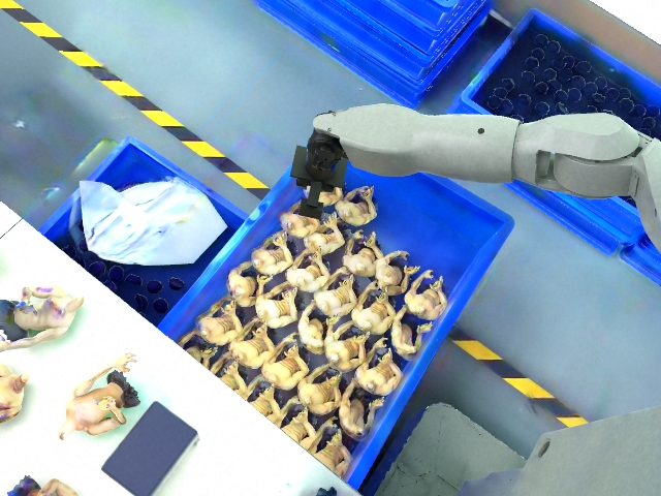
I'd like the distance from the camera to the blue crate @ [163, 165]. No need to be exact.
1.8 meters
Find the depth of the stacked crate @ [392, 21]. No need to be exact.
1.9 meters
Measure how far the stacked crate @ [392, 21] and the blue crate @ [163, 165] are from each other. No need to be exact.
0.8 meters
